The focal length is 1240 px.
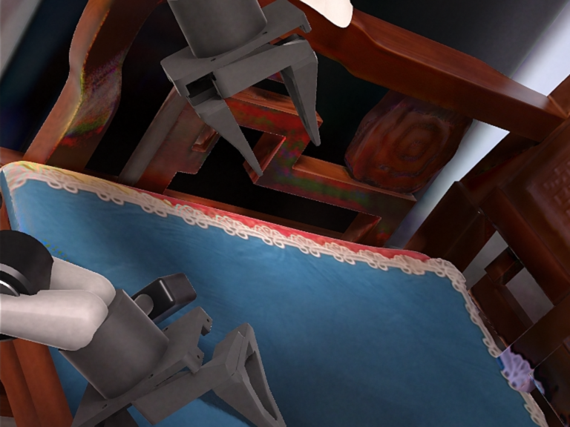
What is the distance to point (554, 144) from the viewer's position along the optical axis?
4.671 feet

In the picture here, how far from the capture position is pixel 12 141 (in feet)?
4.511

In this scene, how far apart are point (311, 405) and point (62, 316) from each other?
38.2cm

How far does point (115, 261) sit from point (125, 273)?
1.6 cm

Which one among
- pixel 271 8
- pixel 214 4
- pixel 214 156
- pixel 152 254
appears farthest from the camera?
pixel 214 156

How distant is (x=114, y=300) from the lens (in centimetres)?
80.2

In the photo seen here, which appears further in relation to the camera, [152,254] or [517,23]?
[517,23]

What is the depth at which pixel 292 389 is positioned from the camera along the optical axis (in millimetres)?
1103

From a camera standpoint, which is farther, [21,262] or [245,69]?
[245,69]

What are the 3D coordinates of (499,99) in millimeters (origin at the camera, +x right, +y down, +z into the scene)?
(234, -125, 1356)

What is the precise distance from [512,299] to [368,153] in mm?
245

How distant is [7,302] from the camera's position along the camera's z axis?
76.3 cm

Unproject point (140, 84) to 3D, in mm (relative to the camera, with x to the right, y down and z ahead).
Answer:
(-161, -144, 1386)

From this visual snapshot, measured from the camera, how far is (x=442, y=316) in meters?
1.381

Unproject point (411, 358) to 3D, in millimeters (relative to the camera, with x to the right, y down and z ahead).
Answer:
(130, 149, 1270)

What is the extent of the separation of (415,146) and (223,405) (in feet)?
1.485

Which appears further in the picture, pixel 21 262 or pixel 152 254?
pixel 152 254

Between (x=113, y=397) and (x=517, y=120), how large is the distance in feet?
2.403

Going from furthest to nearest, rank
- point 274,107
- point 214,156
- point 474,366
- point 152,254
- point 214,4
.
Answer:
point 214,156, point 474,366, point 274,107, point 152,254, point 214,4

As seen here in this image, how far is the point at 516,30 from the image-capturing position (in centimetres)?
154.8

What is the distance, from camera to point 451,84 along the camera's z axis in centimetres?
131.4

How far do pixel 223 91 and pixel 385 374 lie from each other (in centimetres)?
45.7

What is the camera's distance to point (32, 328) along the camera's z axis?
0.767 meters
